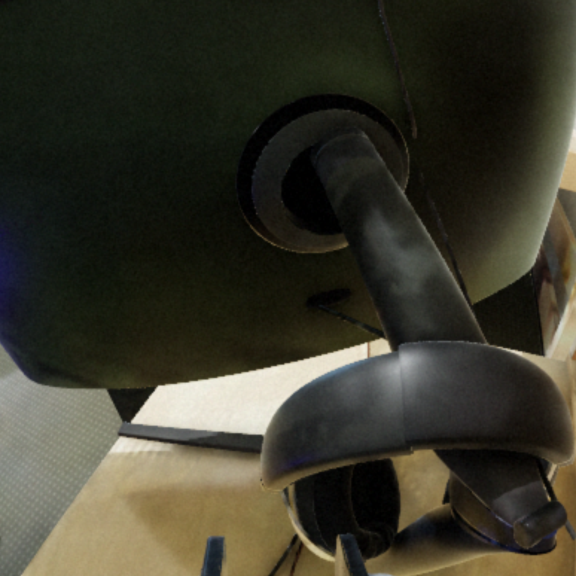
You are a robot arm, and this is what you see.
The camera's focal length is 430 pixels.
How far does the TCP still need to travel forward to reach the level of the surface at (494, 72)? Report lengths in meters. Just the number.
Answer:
0.115
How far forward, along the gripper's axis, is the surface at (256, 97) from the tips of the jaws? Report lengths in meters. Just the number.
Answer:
0.096
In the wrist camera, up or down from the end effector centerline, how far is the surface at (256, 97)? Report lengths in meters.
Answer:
0.226 up
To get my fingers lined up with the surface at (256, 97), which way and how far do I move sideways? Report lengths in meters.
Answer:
0.011 left
